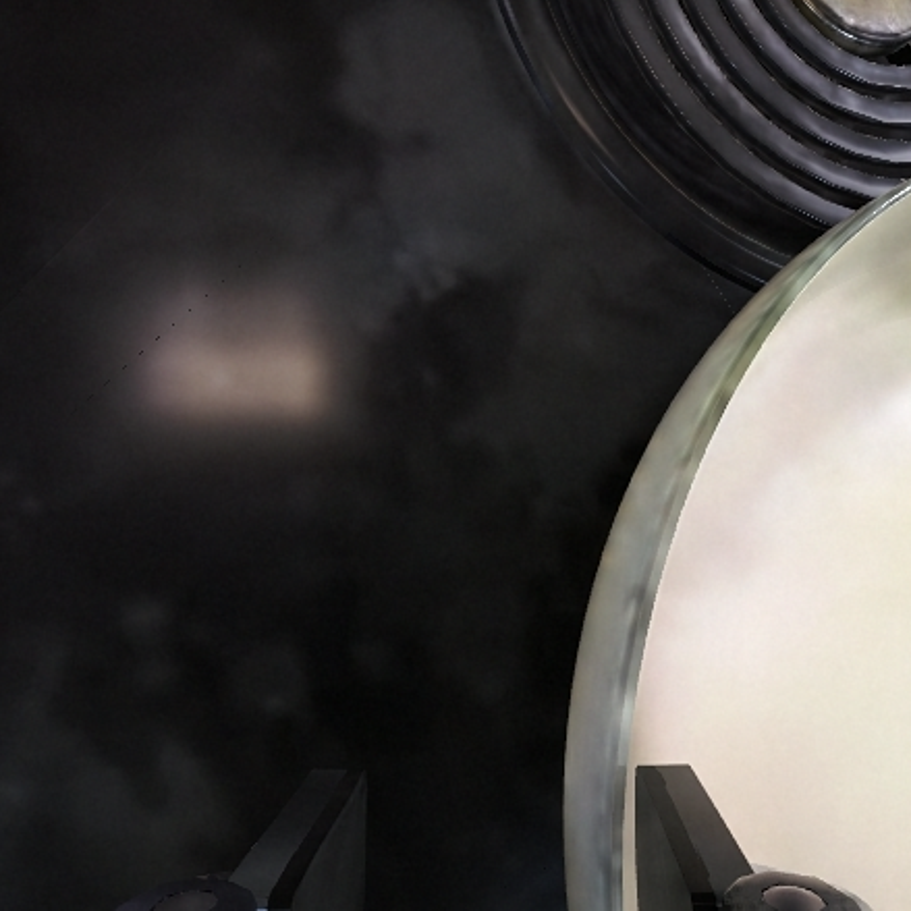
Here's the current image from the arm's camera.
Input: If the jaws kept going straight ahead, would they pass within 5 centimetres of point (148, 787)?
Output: no
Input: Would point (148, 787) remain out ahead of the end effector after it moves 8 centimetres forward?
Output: no
